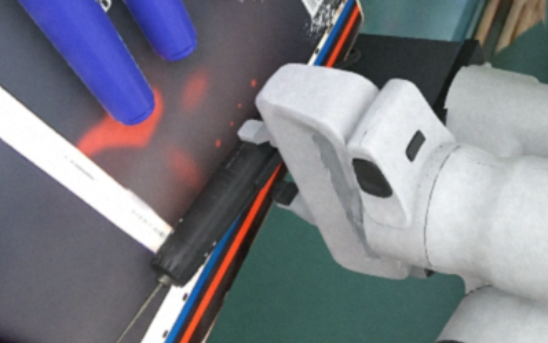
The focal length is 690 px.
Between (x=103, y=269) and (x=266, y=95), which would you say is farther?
(x=103, y=269)

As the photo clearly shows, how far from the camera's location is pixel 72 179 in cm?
46.4

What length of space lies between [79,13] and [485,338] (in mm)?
306

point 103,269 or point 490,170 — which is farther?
point 103,269

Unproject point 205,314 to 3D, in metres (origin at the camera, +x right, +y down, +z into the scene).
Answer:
(-0.058, 0.123, 0.601)

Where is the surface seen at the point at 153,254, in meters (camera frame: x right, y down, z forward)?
(-0.092, 0.063, 0.537)

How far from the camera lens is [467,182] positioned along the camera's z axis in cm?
42.0

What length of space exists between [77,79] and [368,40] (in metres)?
0.631

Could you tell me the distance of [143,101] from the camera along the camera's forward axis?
1.491 feet

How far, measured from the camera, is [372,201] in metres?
0.440

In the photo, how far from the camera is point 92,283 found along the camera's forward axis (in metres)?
0.495

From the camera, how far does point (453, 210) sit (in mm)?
419

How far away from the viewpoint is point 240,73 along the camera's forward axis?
0.578 metres

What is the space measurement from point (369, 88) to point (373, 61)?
55.4cm

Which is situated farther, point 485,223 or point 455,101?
point 455,101

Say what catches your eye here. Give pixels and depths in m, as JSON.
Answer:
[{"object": "black electric screwdriver", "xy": [178, 267], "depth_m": 0.512}]

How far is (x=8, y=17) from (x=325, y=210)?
25.3cm

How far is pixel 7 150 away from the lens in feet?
1.390
